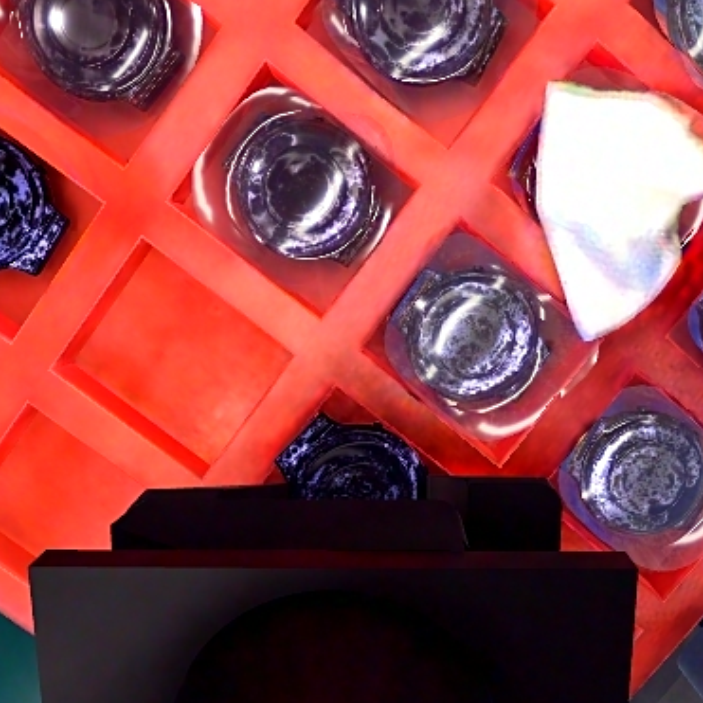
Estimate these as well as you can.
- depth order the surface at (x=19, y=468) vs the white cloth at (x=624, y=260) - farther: the surface at (x=19, y=468)
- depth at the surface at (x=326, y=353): 8.4 inches
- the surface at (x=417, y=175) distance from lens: 8.0 inches
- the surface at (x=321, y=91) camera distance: 7.9 inches
